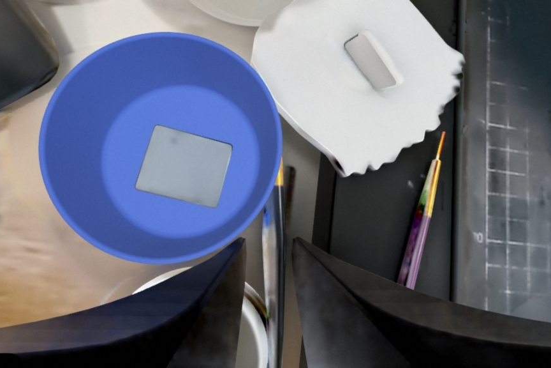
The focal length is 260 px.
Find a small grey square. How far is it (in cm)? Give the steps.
Pixel: (181, 156)
Opposite edges: (144, 156), (225, 177)
Apparent size = √((225 - 144)² + (177 - 156)²) = 84 px
Physical size ≈ 3.6 cm
Distance = focal length · physical size / apparent size = 260 · 3.6 / 84 = 11.1 cm
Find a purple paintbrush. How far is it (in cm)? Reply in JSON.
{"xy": [419, 234], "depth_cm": 10.4}
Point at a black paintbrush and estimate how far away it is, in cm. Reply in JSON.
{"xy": [275, 349], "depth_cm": 10.9}
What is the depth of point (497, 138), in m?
0.117
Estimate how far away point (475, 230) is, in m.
0.111
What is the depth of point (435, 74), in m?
0.113
